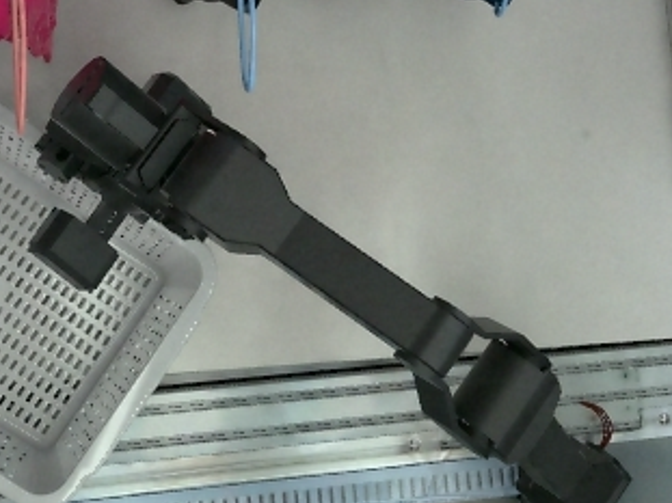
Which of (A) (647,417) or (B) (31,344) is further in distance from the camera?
(A) (647,417)

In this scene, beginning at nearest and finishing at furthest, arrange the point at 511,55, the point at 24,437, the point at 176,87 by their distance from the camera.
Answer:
1. the point at 176,87
2. the point at 24,437
3. the point at 511,55

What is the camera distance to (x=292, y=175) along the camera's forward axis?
119.1 cm

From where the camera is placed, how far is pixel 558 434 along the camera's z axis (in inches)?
38.26

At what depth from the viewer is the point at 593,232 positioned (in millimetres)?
1249

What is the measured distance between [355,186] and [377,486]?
0.29m

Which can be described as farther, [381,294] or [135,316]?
[135,316]

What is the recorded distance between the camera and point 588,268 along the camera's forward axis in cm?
124.8

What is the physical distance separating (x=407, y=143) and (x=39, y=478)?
18.15 inches

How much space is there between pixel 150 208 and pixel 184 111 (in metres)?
0.07

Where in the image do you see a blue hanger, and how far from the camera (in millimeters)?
(251, 7), 837 millimeters

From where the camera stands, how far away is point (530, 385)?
87.6cm

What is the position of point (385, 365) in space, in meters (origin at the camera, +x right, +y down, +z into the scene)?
(0.050, 0.116, 1.278)

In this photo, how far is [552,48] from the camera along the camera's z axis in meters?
1.24

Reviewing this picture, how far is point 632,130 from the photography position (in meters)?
1.26

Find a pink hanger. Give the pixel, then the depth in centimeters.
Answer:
(18, 98), 81.3 centimeters

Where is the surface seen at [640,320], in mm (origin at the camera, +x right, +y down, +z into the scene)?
(302, 69, 1258)

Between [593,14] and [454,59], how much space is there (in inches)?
5.93

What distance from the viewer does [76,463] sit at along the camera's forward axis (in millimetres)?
1043
